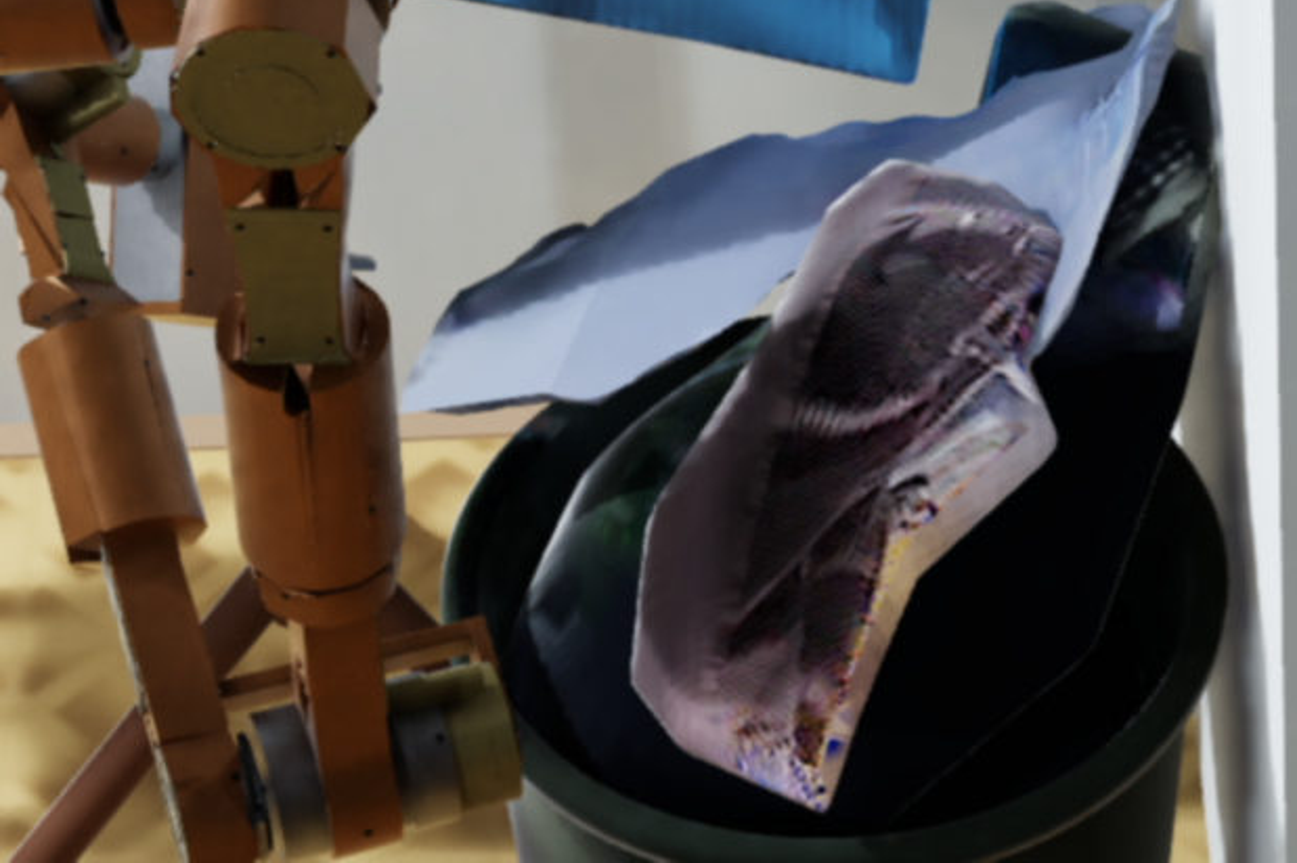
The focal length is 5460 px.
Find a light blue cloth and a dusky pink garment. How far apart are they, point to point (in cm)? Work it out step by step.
Light blue cloth: at (736, 227), depth ≈ 273.3 cm
Dusky pink garment: at (811, 455), depth ≈ 255.6 cm
Gap in the image plane ≈ 11.4 cm
Depth gap = 273.3 − 255.6 = 17.7 cm
Distance = √(gap in the image plane² + depth gap²) = √(11.4² + 17.7²) = 21.1 cm
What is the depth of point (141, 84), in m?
2.48
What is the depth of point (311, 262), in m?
2.01
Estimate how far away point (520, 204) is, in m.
3.55
